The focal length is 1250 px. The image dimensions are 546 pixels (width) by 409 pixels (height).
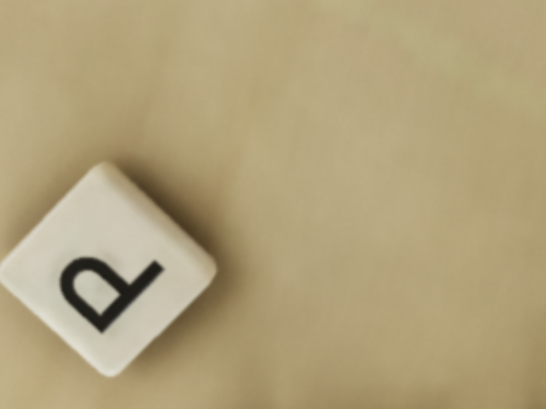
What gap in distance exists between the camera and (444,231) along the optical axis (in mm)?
148

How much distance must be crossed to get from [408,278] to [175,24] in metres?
0.041

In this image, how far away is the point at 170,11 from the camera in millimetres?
146

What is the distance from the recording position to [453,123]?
0.146m

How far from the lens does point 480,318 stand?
150 millimetres

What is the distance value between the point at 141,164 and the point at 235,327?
0.023m

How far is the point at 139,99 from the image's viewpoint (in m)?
0.149

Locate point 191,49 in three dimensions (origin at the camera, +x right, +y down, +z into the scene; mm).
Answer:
(-9, -18, 147)

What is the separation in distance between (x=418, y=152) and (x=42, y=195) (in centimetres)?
4.5

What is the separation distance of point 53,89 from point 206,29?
0.019 meters

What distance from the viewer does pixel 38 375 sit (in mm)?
157

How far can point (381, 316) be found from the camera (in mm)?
151

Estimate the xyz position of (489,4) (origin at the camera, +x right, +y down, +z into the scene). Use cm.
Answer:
(2.5, -2.3, 14.3)

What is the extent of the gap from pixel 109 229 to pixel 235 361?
2.3 centimetres

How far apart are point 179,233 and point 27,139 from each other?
0.070ft

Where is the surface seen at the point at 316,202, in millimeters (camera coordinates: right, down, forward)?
(5, 0, 149)

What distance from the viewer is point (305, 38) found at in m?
0.145

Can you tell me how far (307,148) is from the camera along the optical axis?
0.485 feet
